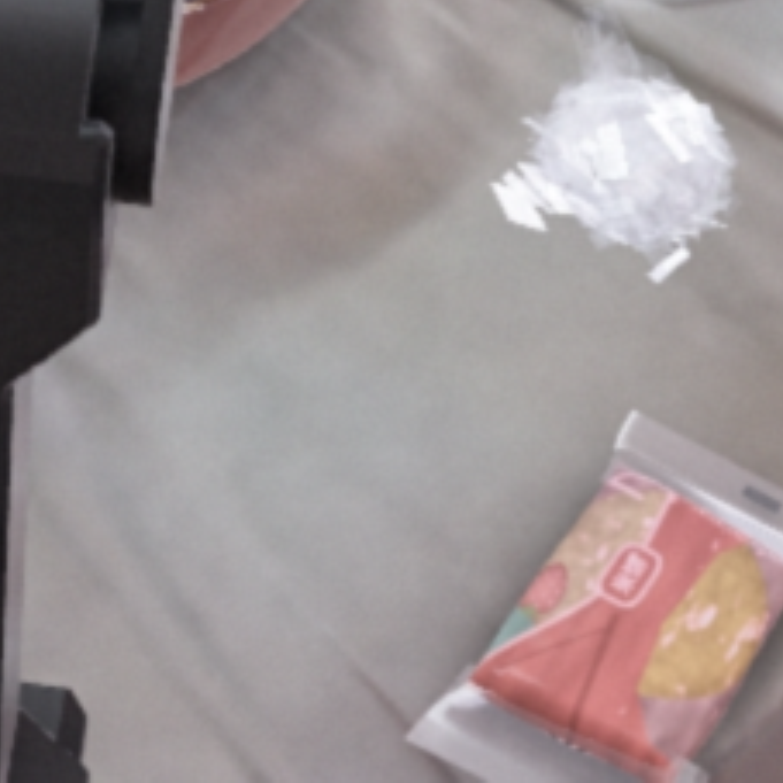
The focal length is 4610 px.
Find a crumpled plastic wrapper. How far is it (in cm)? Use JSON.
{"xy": [615, 122], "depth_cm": 121.3}
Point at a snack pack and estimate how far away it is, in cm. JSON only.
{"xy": [574, 667], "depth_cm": 112.1}
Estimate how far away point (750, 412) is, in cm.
118.3
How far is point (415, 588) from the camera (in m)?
1.151
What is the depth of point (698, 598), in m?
1.131
